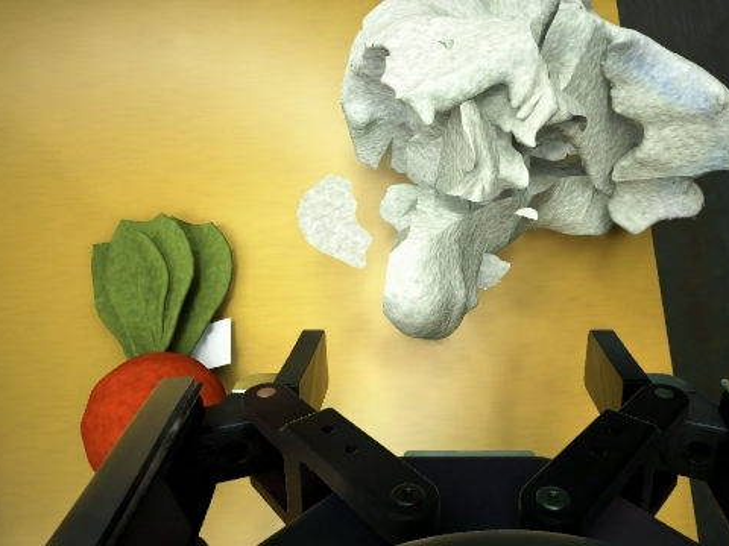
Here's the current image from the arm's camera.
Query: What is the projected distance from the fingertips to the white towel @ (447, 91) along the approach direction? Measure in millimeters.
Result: 35 millimeters.
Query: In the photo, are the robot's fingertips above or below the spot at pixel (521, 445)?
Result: Above.
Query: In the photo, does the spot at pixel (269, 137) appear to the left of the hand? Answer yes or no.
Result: Yes.
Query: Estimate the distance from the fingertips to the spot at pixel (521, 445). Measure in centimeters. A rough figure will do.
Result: 14 centimeters.
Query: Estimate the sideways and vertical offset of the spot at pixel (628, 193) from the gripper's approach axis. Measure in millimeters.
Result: Right 94 millimeters, up 39 millimeters.
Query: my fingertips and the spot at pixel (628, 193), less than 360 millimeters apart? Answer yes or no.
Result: Yes.
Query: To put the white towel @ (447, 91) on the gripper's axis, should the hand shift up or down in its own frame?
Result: Up.
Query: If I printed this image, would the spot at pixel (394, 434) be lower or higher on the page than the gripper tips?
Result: Lower.
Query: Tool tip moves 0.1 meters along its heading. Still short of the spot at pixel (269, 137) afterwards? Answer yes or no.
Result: Yes.
